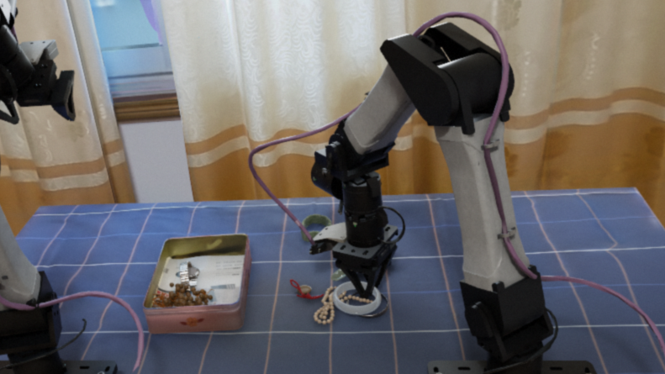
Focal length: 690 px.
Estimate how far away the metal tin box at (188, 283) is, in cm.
113.2
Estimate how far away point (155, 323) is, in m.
1.068
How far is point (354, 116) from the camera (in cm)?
93.0
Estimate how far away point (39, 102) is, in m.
0.996
